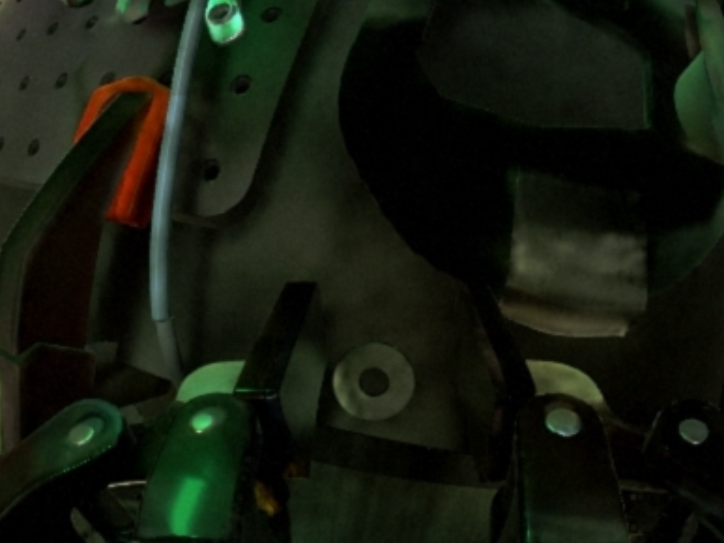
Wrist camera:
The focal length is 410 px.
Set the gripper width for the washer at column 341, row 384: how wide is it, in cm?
approximately 2.0 centimeters
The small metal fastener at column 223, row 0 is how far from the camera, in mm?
approximately 99 millimeters
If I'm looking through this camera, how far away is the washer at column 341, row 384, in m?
approximately 0.097 meters
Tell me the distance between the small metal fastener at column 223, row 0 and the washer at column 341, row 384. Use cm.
approximately 11.6 centimeters
